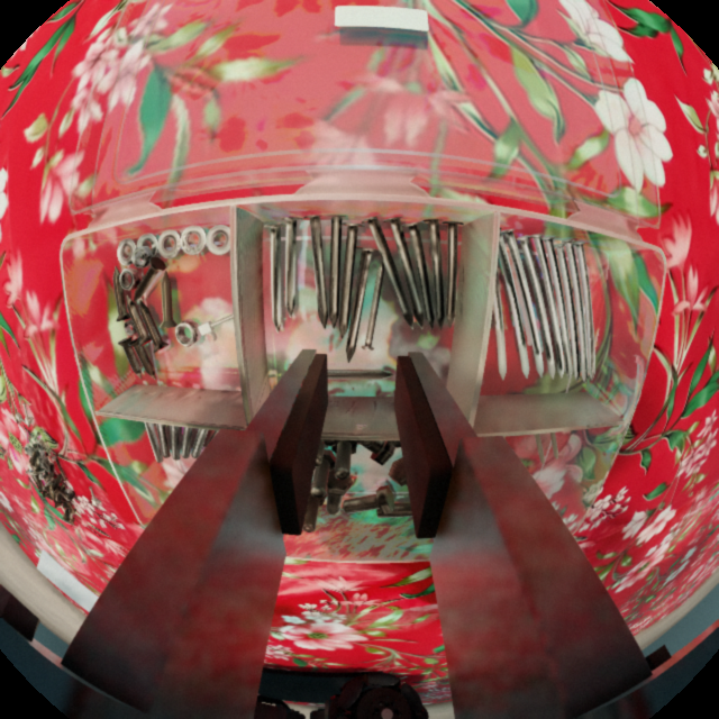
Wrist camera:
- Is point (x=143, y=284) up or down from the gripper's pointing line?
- up
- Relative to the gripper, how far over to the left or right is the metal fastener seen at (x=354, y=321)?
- left: 0.3 centimetres
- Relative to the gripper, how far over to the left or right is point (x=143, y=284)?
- left: 9.4 centimetres
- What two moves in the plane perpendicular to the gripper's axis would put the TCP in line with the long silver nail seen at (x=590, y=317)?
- right: 10.3 centimetres; up: 1.2 centimetres
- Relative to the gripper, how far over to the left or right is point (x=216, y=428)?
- left: 5.2 centimetres
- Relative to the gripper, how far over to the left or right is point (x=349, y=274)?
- left: 0.4 centimetres
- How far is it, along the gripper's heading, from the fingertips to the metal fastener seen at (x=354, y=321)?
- 3.8 centimetres
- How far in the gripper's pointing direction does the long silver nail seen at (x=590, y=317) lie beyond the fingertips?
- 3.9 centimetres
